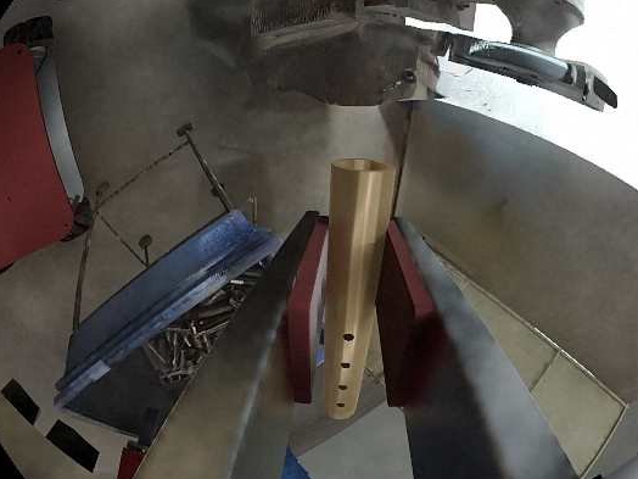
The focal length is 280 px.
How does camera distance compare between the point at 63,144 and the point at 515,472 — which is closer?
the point at 515,472

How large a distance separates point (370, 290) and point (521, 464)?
0.194ft

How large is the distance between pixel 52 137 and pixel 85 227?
334 millimetres

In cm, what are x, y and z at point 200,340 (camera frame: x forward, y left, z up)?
(42.2, 20.3, -17.0)

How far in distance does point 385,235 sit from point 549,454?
5.7 cm

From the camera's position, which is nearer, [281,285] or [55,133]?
[281,285]

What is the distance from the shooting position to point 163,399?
51.4 centimetres

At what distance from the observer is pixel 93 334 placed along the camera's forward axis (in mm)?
331

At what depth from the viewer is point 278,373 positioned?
3.1 centimetres

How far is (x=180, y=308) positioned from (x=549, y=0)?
61.4 centimetres

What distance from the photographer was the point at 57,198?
0.499m

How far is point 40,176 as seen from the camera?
443mm

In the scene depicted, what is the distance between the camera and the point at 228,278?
1.037ft

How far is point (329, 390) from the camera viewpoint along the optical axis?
9.6cm

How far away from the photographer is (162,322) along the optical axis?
291 millimetres

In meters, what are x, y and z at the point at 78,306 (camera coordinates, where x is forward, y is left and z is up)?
(0.398, 0.478, -0.134)

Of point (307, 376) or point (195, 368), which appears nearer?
point (307, 376)
